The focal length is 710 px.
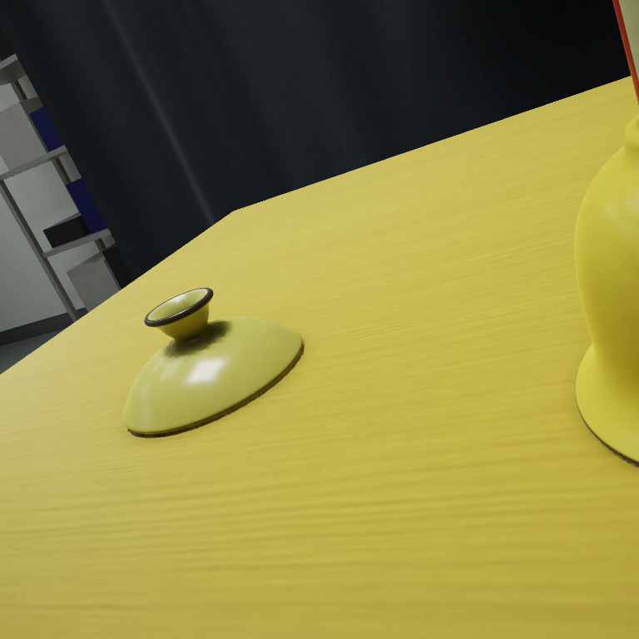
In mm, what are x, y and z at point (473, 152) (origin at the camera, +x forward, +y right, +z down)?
(483, 105, -114)

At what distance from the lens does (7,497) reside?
25.5cm

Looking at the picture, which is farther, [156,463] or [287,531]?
[156,463]

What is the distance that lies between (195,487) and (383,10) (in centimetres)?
87.4

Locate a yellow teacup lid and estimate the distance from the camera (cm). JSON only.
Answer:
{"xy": [176, 376], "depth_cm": 25.4}

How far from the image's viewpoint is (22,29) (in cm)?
120.6

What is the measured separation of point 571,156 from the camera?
0.372m

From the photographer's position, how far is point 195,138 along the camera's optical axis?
3.785 ft

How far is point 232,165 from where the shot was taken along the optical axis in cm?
117.4

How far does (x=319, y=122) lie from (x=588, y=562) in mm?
977

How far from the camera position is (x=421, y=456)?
17.4 centimetres

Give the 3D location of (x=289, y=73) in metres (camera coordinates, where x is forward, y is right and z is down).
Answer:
(1.031, -0.043, -0.357)

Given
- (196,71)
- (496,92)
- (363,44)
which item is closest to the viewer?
(496,92)

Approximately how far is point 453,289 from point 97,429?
150 millimetres

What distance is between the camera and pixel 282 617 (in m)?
0.141

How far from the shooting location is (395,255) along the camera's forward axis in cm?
33.6

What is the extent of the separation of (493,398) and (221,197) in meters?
1.046

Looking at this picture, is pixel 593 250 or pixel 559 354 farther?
pixel 559 354
